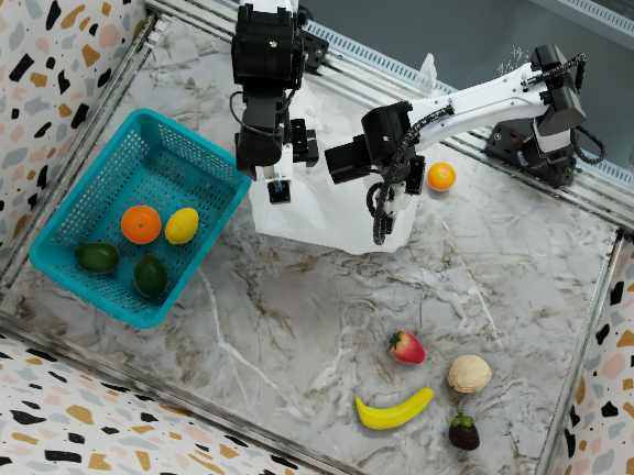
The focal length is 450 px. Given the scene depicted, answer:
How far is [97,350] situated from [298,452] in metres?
0.44

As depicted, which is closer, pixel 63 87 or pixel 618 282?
pixel 63 87

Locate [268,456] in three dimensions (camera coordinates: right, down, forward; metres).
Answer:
(-0.093, 0.419, 0.864)

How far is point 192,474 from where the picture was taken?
2.155ft

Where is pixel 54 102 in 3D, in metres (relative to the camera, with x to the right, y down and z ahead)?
(-0.510, -0.263, 0.898)

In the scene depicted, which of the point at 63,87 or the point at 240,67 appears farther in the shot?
the point at 63,87

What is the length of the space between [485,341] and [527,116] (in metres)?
0.51

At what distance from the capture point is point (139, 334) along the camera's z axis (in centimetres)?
89.1

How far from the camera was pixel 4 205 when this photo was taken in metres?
0.89

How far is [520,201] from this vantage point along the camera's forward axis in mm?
991

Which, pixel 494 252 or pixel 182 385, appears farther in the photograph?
pixel 494 252

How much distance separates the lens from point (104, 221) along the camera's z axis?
3.011ft

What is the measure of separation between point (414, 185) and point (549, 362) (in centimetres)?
50.8

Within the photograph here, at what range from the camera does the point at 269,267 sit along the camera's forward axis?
3.049 feet

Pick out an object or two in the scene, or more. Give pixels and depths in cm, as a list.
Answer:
- red fruit [410,353]: 87.4 cm
- dark purple mangosteen [465,430]: 85.0 cm
- yellow banana [422,399]: 88.2 cm
- large orange [140,223]: 87.1 cm
- dark green avocado [107,262]: 85.8 cm
- cream colored pear [477,375]: 86.2 cm

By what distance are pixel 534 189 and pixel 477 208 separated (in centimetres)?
14.5

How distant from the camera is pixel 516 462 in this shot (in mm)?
898

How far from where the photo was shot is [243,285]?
920mm
